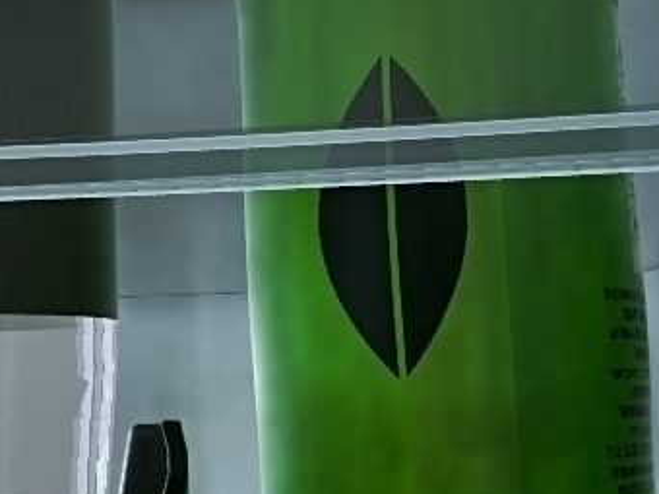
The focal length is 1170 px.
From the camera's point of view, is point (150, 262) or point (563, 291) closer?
point (563, 291)

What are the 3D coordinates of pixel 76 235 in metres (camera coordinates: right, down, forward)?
(-0.040, -0.002, 0.181)

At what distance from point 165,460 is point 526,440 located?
0.174 feet

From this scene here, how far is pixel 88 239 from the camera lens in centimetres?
18.4

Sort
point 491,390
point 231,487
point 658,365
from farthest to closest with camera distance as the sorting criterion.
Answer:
1. point 231,487
2. point 658,365
3. point 491,390

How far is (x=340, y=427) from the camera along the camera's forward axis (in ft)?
0.559

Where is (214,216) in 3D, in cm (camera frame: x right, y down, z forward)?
(-3.3, -0.9, 33.7)

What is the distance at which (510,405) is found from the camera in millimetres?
166

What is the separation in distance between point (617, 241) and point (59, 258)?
8.4cm

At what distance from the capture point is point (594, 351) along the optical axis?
0.172 m

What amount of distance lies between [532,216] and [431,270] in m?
0.016

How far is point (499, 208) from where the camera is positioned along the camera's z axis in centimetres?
16.8

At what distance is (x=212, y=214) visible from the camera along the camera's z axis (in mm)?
337

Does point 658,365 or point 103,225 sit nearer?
point 103,225

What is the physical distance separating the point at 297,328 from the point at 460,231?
1.14 inches

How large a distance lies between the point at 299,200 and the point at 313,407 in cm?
3.1

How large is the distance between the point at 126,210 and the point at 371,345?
18.6cm

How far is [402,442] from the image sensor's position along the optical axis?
166 millimetres

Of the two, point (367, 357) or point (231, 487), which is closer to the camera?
point (367, 357)

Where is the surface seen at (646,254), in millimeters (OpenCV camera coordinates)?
(77, 2, 294)

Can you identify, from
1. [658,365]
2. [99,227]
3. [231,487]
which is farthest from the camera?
[231,487]

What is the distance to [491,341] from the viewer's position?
0.166m

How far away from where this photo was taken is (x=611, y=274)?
0.577 feet
